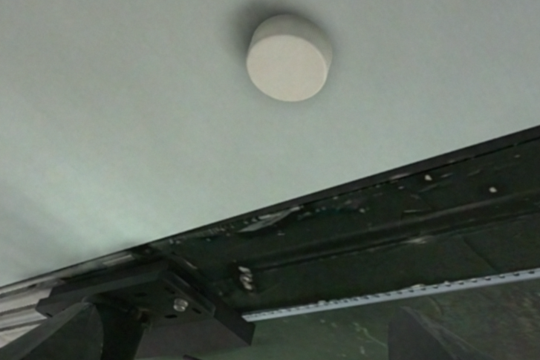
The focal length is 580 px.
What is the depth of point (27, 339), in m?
0.114
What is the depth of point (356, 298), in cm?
48.6
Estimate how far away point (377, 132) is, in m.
0.335
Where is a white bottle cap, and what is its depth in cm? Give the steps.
Location: (285, 53)
Edge pixels: (275, 98), (302, 17)
Size in pixels = sqrt((302 - 275)^2 + (98 - 17)^2) = 85 px
Physical size ≈ 4.4 cm
Depth = focal length * physical size / size in pixels = 580 * 4.4 / 85 = 30.0 cm
